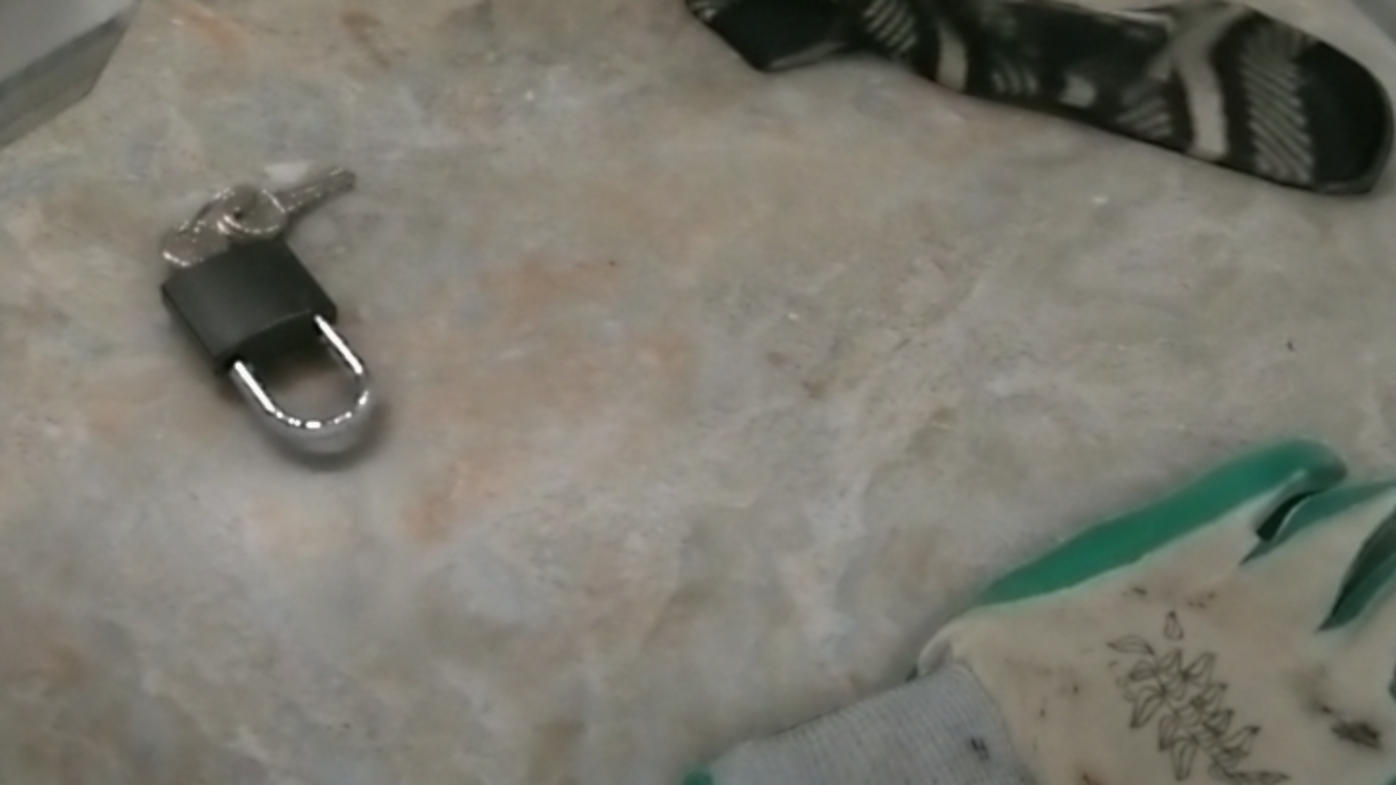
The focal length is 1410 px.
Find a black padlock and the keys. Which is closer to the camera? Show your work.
Black padlock: at (271, 320), depth ≈ 33.1 cm
Keys: at (258, 207), depth ≈ 36.8 cm
Compare the depths: 33.1 < 36.8
Answer: black padlock
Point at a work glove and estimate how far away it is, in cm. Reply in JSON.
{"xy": [1173, 648], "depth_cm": 30.9}
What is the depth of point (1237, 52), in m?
0.499
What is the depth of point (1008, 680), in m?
0.291
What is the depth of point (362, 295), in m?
0.359
